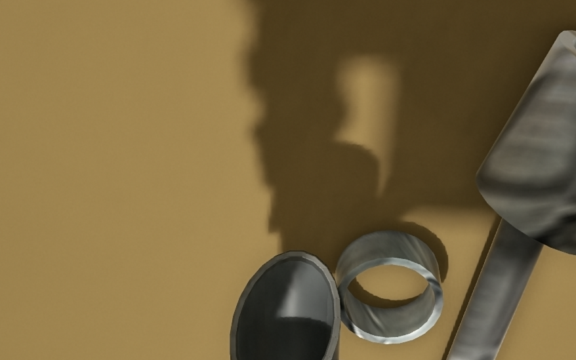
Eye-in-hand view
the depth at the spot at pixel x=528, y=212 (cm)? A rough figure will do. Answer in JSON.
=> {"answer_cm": 20}
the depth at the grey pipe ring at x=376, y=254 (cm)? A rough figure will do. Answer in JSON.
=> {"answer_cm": 23}
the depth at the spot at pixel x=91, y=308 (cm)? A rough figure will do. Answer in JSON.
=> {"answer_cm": 25}
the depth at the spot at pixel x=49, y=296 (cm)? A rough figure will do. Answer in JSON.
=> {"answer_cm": 25}
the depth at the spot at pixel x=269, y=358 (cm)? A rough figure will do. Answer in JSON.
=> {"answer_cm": 21}
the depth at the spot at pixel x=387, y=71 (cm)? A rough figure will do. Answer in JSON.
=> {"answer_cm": 22}
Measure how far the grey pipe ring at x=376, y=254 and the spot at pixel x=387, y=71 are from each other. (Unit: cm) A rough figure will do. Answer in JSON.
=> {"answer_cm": 4}
